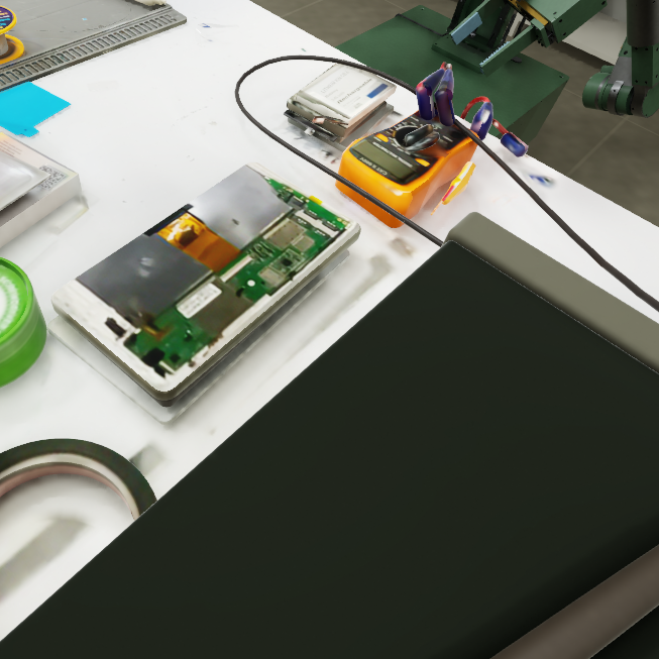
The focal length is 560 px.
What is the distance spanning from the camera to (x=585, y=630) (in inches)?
4.53

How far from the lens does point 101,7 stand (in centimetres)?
55.0

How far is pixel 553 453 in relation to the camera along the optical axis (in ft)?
0.49

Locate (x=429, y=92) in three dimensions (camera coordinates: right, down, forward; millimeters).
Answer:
(74, -187, 454)

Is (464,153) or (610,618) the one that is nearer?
(610,618)

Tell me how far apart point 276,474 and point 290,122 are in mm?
420

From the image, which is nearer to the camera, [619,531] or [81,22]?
[619,531]

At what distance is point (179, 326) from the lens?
318 millimetres

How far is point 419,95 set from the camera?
45.6cm

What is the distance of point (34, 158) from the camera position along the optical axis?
0.38 meters

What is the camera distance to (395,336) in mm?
162

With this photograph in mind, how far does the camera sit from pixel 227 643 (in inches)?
4.25

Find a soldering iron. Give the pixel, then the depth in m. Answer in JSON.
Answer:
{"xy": [543, 654], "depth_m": 0.111}

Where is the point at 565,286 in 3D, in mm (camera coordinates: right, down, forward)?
(71, -14, 185)

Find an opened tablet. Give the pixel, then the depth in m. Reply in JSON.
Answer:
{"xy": [166, 319], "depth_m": 0.319}

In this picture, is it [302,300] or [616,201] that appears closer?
[302,300]

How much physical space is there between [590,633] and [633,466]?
0.05m

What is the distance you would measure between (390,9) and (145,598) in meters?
2.59

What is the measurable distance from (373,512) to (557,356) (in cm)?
7.5
